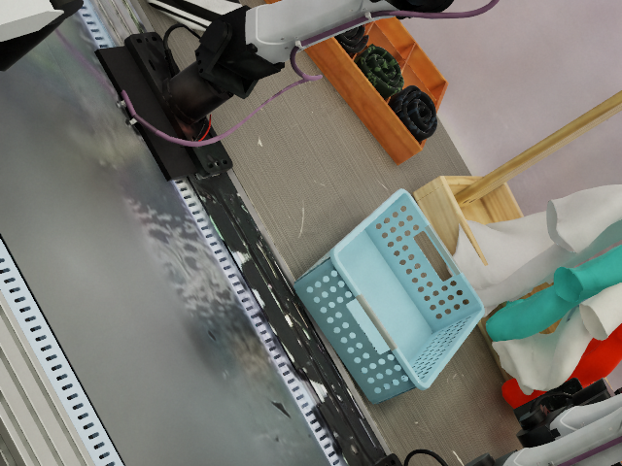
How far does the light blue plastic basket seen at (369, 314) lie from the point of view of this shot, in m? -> about 1.94 m
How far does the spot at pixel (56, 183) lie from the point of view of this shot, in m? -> about 1.72 m
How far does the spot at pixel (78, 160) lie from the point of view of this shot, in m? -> about 1.77 m
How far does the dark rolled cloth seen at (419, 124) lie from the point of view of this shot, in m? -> about 2.40 m
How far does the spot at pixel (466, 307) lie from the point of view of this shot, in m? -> about 2.21 m
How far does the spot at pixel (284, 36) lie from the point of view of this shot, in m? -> about 1.87 m
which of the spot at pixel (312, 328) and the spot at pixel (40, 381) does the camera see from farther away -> the spot at pixel (312, 328)
